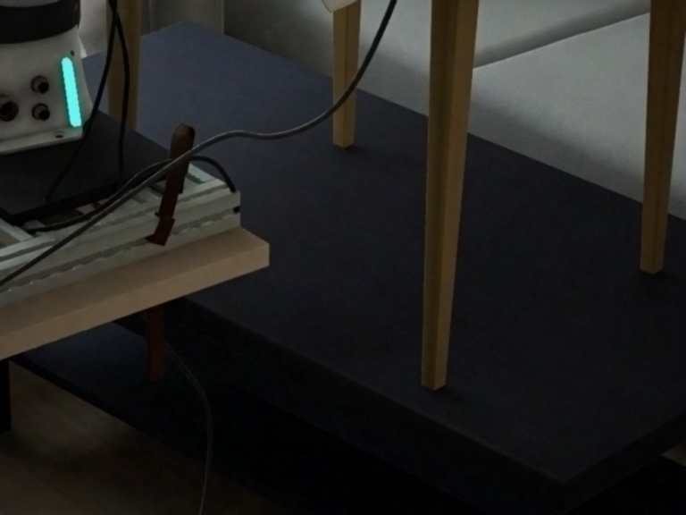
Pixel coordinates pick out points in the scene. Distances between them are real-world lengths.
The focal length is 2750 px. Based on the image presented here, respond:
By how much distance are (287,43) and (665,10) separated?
1087 mm

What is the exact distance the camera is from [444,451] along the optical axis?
117.90 inches

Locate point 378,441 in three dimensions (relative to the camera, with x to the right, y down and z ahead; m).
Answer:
(0.039, 0.205, 3.069)

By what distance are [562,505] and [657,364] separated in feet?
0.94

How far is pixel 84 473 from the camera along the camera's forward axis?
368.5 cm

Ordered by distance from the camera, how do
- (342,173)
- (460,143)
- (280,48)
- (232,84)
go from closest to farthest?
(460,143) → (342,173) → (232,84) → (280,48)

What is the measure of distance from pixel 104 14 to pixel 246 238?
1.41 m

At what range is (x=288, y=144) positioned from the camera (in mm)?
3605

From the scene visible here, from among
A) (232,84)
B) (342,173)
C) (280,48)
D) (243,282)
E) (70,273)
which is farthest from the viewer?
(280,48)

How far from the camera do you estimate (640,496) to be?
338.3 cm

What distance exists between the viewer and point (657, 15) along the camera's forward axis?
10.347 feet

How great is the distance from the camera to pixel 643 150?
11.870 feet

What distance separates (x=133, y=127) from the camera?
10.759 feet

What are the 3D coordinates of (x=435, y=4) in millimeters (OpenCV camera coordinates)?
(96, -262, 2849)

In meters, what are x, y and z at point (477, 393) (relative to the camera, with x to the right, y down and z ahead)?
(0.149, 0.151, 3.042)

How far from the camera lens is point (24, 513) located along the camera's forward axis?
3.60m

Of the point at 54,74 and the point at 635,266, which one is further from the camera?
the point at 635,266

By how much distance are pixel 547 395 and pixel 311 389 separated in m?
0.27

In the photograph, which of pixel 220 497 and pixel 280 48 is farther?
pixel 280 48

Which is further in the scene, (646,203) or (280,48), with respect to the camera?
(280,48)

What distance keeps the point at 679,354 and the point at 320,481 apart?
1.694ft

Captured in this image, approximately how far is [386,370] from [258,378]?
17.6 centimetres

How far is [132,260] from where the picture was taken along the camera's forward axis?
2.63 m
